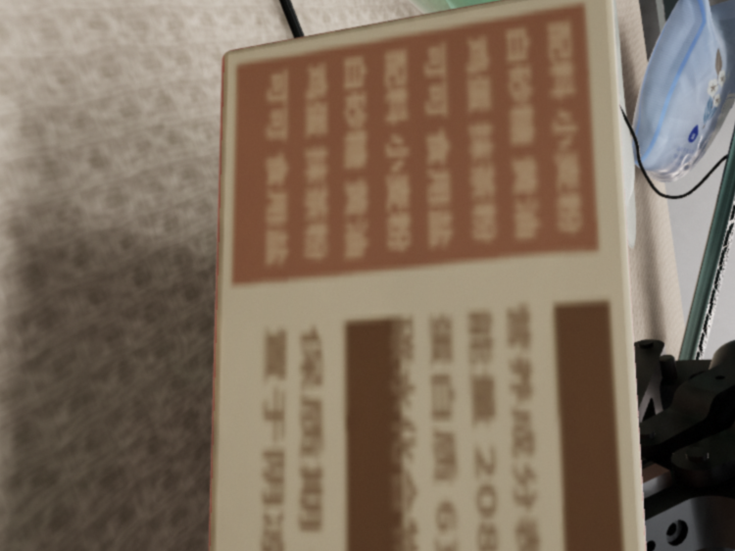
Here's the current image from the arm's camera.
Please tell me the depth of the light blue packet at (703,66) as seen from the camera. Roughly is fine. 68 cm.
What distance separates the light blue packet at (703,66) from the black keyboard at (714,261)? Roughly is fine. Around 18 cm, point to point.
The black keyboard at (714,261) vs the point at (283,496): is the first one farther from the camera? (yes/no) Yes.
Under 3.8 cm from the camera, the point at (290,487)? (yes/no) No.
